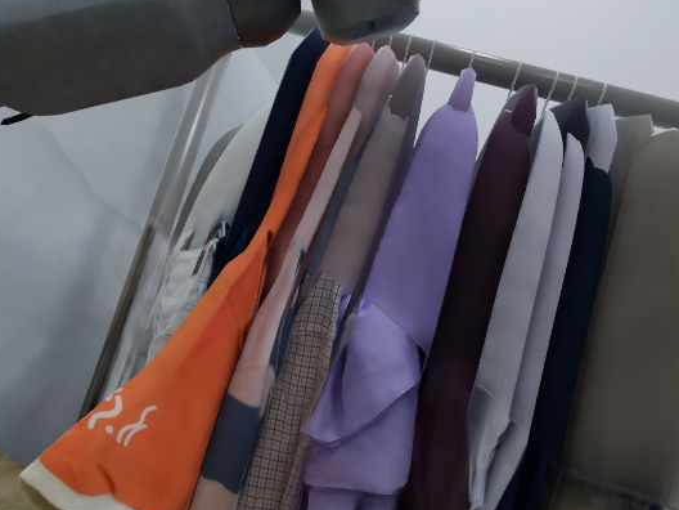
Verify: the spot at pixel [234, 7] has smaller depth from the camera than the spot at pixel [1, 474]. Answer: Yes.
Estimate depth: the orange garment at [151, 437]. Answer: Approx. 13.1 inches.
What's the z-distance of the spot at pixel [301, 462] from the camera? Answer: Approx. 13.4 inches.
Guess how far the spot at pixel [399, 249] is from the lens. Answer: Approx. 14.3 inches.
Estimate how far from the lens the spot at pixel [304, 389] is. Answer: Approx. 14.0 inches.
